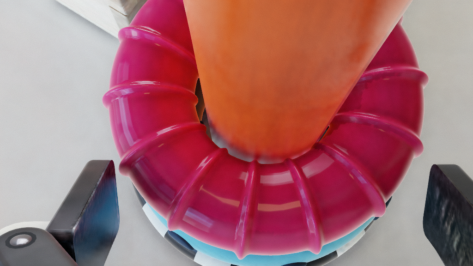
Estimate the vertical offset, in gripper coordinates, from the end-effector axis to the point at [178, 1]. 5.1 cm up
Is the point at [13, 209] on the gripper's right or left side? left
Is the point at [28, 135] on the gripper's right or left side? left
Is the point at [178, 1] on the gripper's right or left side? left
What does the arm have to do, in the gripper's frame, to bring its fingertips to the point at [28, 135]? 9.8 cm left, 1.1 cm down and 6.0 cm forward
